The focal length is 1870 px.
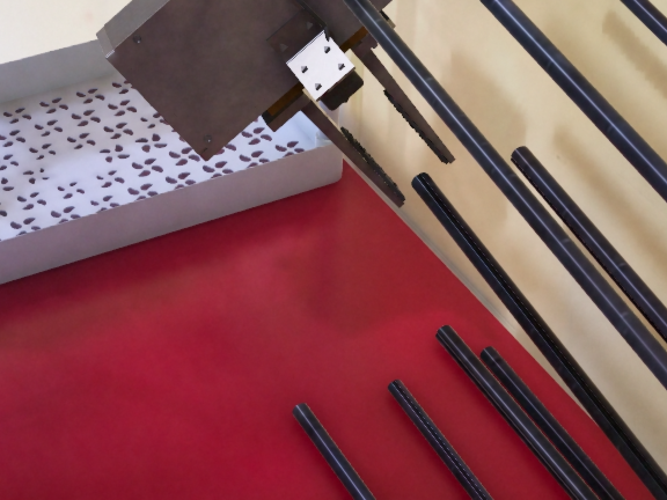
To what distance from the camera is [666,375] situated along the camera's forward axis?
728 mm

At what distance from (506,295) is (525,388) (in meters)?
0.233

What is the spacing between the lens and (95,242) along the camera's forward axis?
1314mm

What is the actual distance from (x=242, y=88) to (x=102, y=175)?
1.332 feet

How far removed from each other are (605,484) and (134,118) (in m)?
0.505

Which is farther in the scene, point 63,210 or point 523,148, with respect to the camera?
point 63,210

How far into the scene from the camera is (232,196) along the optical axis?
135.3 cm

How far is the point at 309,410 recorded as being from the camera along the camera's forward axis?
119.0 cm

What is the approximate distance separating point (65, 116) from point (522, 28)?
0.624 meters

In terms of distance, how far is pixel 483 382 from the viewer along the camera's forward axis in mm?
1215

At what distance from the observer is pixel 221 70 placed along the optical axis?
998 millimetres

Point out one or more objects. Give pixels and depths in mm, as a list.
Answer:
- black bar (535, 403): 1200 mm

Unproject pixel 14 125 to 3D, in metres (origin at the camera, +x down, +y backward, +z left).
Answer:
(-0.096, -1.437, 0.245)

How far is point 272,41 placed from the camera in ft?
3.269

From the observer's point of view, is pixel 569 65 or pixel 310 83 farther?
pixel 310 83

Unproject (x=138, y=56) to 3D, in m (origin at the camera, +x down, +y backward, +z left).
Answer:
(-0.102, -0.984, 0.103)

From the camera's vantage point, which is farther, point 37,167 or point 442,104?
point 37,167

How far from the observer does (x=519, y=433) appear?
118.5 cm
